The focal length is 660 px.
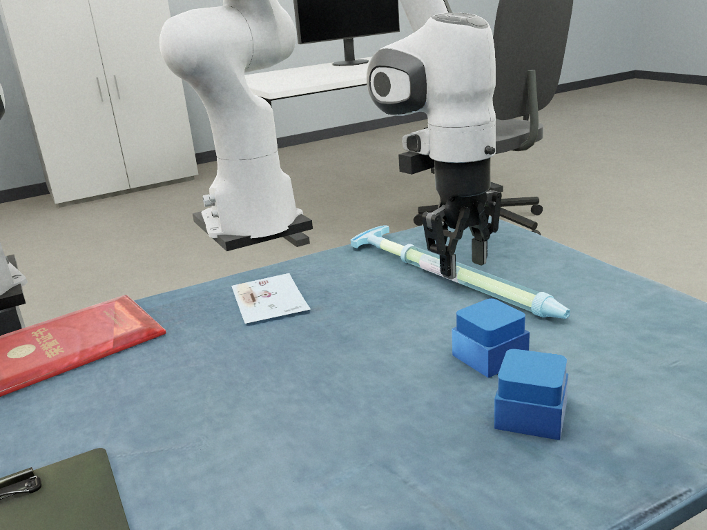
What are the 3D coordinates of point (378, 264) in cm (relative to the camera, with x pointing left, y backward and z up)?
(-4.0, -105.6, 0.1)

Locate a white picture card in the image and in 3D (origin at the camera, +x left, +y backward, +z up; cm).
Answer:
(267, 305), at (12.4, -94.7, -5.8)

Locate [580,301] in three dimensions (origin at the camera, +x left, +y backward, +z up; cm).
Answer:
(-30.7, -88.8, -5.0)

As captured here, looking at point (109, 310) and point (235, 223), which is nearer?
point (109, 310)

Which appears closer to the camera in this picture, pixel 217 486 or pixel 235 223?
pixel 217 486

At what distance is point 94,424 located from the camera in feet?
2.357

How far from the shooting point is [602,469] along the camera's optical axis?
594mm

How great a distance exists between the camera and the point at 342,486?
0.600 metres

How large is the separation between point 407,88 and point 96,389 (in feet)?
1.747

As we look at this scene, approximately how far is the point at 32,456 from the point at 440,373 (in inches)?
17.39

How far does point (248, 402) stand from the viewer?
733mm

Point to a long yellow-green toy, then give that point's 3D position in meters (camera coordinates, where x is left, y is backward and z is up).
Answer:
[530,299], at (-0.230, -0.855, -0.045)

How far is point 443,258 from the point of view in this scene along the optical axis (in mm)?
920

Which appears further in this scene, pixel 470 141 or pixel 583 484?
pixel 470 141

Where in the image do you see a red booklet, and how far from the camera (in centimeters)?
(39, 341), 88.0 centimeters

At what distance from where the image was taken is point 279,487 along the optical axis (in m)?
0.605

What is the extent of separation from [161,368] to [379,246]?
424 millimetres

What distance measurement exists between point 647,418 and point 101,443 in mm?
556

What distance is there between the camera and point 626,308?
863 mm

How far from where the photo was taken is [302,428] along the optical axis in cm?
68.2
